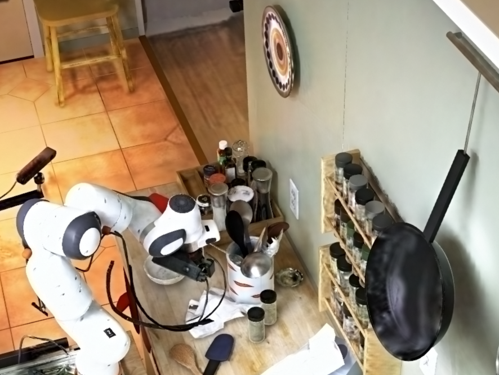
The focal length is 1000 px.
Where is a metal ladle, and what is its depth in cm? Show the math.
Location: (256, 260)
Edges: (244, 276), (266, 254)
Size in pixels = √((266 - 244)² + (276 - 254)²) = 31 px
Actual size ≈ 8.9 cm
Depth = focal length · actual size / size in pixels = 1000 · 8.9 / 31 = 287.1 cm
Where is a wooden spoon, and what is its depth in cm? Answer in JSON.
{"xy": [178, 350], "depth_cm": 290.2}
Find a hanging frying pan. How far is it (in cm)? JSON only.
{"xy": [423, 281], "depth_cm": 200.7}
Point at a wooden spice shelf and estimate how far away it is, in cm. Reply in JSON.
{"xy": [377, 357], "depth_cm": 244.9}
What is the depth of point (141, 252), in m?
3.232
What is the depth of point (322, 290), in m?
2.695
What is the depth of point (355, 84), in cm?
234.2
